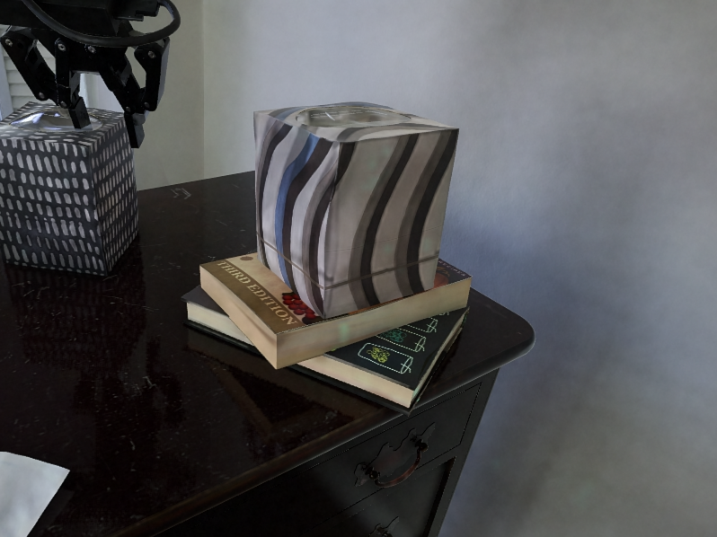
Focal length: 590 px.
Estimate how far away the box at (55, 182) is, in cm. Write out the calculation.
Real size ≈ 16.8 cm
Edges: (50, 103), (62, 270)
Size in pixels = √((62 - 50)² + (270 - 103)²) = 167 px
Depth = focal length × real size / size in pixels = 590 × 16.8 / 167 = 59.4 cm
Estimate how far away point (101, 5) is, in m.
0.360
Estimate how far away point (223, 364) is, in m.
0.489
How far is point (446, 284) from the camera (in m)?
0.505
